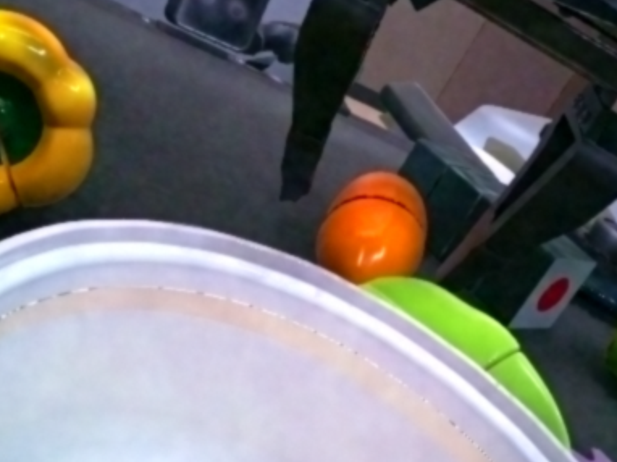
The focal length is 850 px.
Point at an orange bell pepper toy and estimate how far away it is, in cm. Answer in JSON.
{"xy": [13, 52], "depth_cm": 20.5}
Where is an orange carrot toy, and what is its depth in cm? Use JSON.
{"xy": [402, 191], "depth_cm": 30.5}
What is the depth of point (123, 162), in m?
0.297
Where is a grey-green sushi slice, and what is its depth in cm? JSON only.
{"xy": [456, 193], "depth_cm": 37.5}
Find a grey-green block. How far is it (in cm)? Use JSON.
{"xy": [436, 160], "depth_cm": 38.5}
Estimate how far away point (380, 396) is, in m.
0.171
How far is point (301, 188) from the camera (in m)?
0.293
